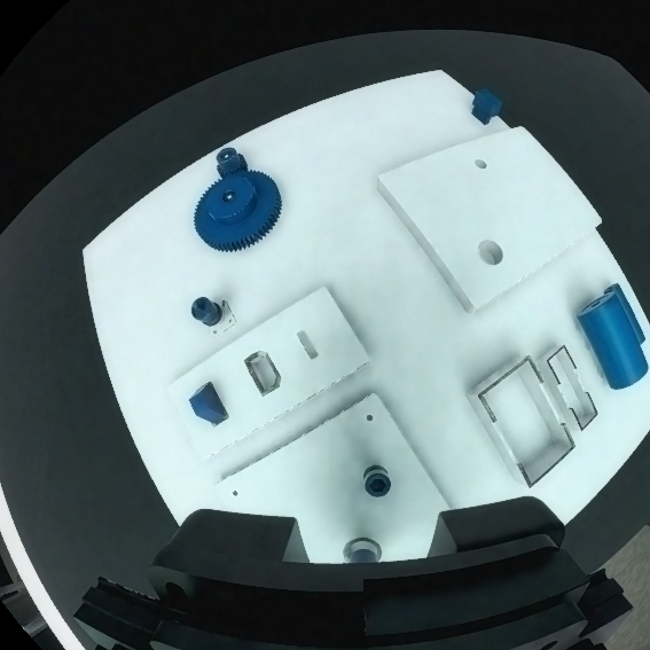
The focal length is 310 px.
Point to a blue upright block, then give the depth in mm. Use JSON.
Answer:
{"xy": [205, 401], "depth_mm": 152}

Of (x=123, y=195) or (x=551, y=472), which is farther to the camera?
(x=123, y=195)

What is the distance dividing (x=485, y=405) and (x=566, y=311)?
100 mm

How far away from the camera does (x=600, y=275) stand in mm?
166

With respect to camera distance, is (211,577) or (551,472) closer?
(211,577)

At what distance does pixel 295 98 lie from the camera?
0.773 ft

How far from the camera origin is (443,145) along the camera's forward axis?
20.1cm

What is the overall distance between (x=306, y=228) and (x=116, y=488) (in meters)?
0.24

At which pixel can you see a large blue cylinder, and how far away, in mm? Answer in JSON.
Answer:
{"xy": [624, 351], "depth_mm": 125}

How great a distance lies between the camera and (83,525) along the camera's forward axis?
172mm

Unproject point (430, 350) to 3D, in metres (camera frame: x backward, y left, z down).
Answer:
(-0.169, -0.060, 0.014)

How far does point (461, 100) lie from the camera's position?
0.697 feet

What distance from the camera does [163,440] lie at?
17.4 centimetres

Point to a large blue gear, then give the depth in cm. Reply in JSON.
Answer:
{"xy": [252, 216], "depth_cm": 18.9}

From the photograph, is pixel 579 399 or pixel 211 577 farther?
pixel 579 399

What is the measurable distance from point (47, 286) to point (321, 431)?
12.04 inches

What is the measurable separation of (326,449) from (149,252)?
18.7cm

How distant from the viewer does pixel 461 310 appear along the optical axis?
172mm

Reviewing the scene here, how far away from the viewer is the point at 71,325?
21.0 cm

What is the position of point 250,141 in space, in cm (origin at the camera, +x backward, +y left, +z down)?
(-21.8, 6.5, -14.9)
